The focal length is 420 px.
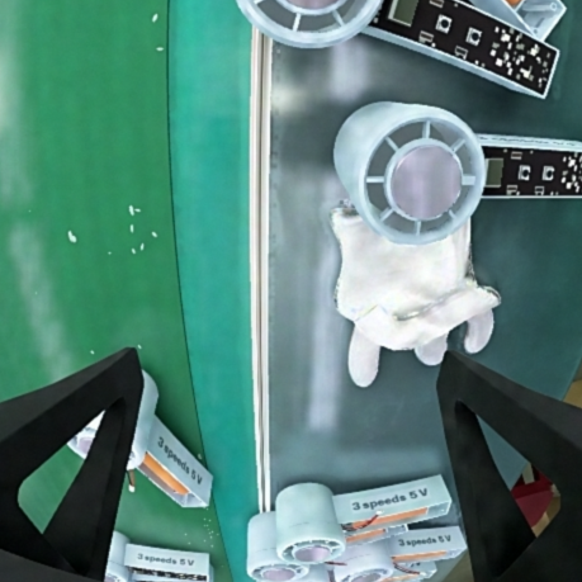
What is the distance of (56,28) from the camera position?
0.173 meters

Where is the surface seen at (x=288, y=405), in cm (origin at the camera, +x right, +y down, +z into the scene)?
(-0.2, 8.4, 30.2)

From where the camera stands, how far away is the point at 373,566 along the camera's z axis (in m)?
0.336

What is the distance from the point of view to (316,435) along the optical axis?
320 millimetres

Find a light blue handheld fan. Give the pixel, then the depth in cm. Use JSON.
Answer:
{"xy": [429, 155], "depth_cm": 14.5}

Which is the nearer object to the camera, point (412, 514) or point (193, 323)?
point (193, 323)

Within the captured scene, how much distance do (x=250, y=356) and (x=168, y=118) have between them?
15.8 centimetres

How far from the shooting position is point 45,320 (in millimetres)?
273

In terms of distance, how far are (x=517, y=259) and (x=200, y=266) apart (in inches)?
7.70

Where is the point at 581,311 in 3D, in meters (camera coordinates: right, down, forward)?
(0.212, 0.023, 0.261)

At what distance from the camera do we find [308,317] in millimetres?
262

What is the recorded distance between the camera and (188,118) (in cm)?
20.0

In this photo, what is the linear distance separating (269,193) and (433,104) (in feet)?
0.327

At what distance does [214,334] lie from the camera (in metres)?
0.269

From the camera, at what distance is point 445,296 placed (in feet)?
0.776

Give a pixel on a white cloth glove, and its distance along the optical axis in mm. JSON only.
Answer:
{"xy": [406, 284], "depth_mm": 230}

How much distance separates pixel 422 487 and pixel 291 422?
0.144 m

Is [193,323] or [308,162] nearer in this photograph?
[308,162]

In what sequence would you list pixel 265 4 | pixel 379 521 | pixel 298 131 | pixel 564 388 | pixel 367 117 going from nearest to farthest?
pixel 265 4 < pixel 367 117 < pixel 298 131 < pixel 564 388 < pixel 379 521
